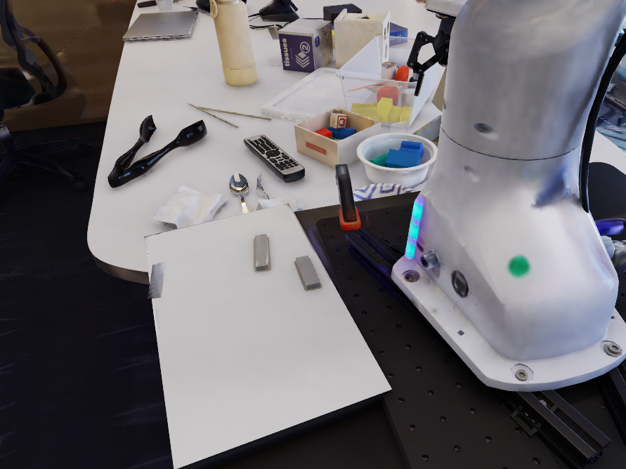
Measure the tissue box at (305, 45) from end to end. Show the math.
Real size: about 16.5 cm
Opposite edges: (280, 47), (332, 44)
Size in pixels = sqrt((332 - 280)^2 + (47 - 44)^2) = 52 px
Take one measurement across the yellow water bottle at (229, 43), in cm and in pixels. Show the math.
Real size: about 8.9 cm
Opposite edges: (218, 45), (251, 40)
Size in pixels = sqrt((251 - 218)^2 + (45 - 40)^2) = 33 px
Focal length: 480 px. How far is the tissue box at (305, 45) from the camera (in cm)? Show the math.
Distance from the camera = focal length * real size / size in pixels = 480 * 16.5 / 52 = 152.3 cm
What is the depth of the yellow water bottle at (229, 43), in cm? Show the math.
Distance from the camera = focal length * real size / size in pixels = 480 * 8.9 / 33 = 129.5 cm
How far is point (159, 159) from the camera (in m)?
1.015
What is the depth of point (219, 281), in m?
0.490
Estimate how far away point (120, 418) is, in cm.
141.3
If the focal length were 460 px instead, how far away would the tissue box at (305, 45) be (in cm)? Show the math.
Distance from the camera = focal length * real size / size in pixels = 460 * 16.5 / 52 = 146.0 cm
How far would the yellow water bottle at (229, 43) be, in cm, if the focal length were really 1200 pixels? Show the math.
Distance from the camera = focal length * real size / size in pixels = 1200 * 8.9 / 33 = 323.6 cm
